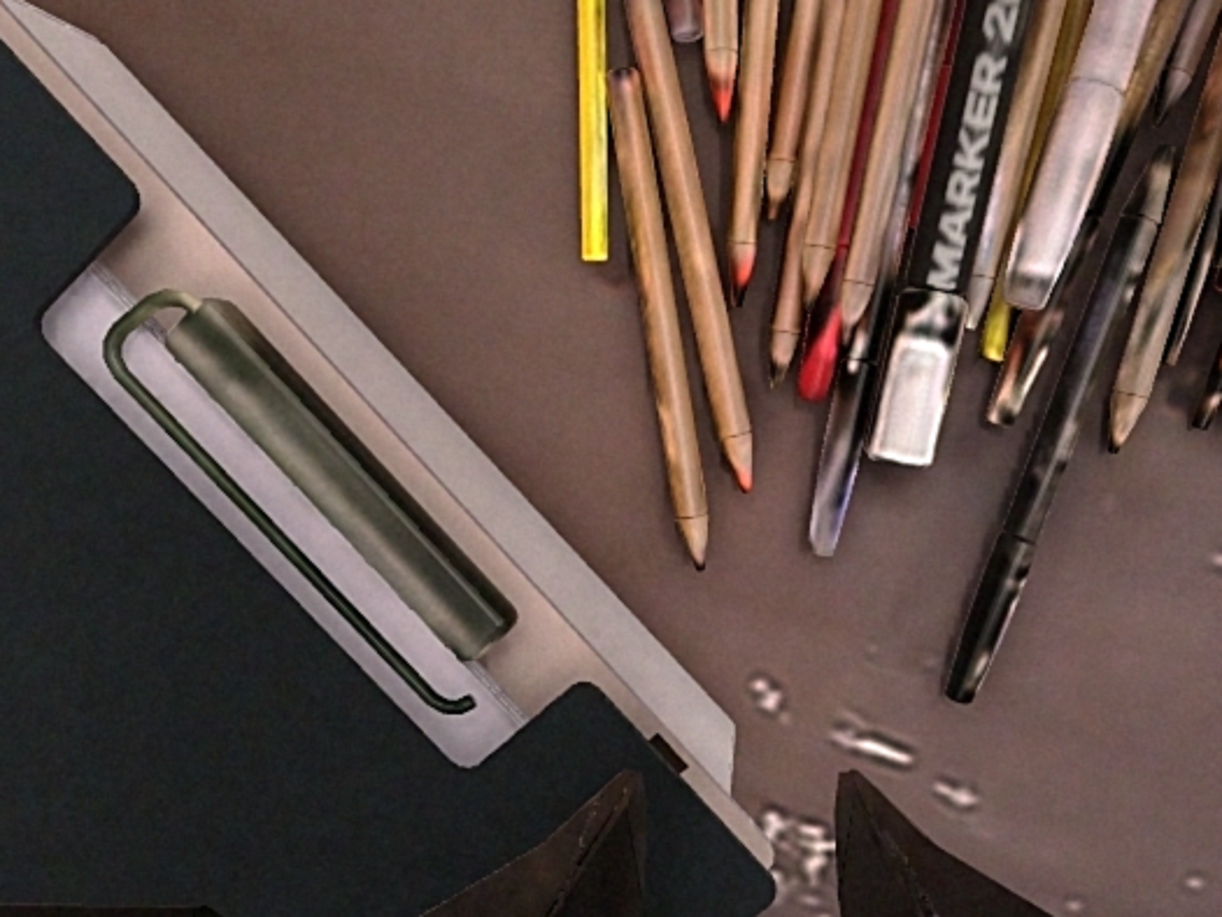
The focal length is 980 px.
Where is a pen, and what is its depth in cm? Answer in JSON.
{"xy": [1009, 548], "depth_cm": 25.2}
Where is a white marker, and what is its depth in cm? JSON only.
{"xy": [1071, 166], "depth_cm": 22.3}
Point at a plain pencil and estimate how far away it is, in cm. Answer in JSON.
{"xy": [853, 70], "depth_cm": 22.5}
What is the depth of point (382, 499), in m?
0.187
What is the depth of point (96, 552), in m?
0.187
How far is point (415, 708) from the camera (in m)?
0.198
